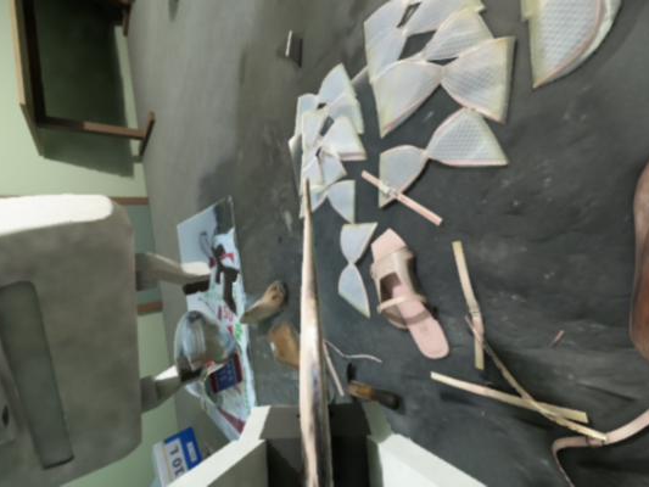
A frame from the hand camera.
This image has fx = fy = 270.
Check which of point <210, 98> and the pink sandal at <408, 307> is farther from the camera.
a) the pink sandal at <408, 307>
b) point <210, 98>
b
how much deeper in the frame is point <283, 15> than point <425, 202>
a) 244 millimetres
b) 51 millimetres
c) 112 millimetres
a
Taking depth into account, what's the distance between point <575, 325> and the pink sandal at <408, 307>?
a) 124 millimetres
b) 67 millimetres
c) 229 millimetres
c
